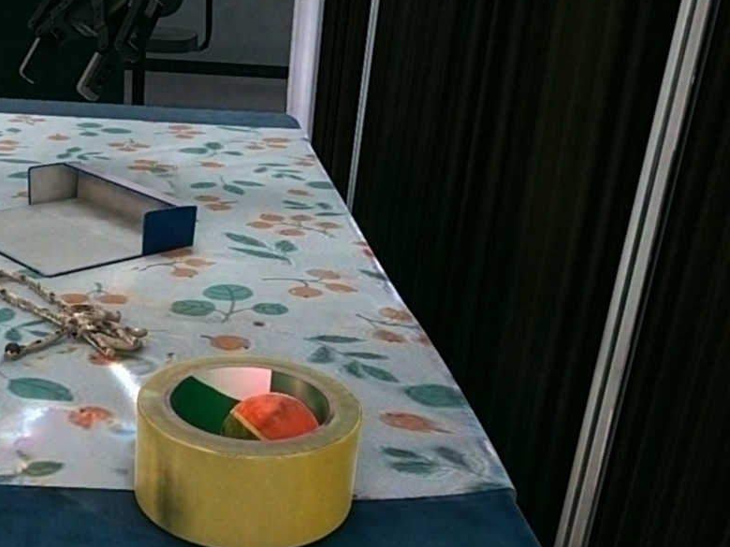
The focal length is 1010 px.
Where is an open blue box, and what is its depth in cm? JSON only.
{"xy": [101, 215], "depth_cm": 87.4}
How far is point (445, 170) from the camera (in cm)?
116.7
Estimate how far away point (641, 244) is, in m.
0.883
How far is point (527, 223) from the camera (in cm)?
105.0
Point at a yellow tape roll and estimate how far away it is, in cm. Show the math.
Position in the image: (220, 478)
Edges: (135, 447), (356, 459)
Span in the image = √((356 − 135)² + (459 − 447)²) = 221 px
True span ≈ 9.8 cm
Depth = focal length × true span / span in the image = 1010 × 9.8 / 221 = 44.8 cm
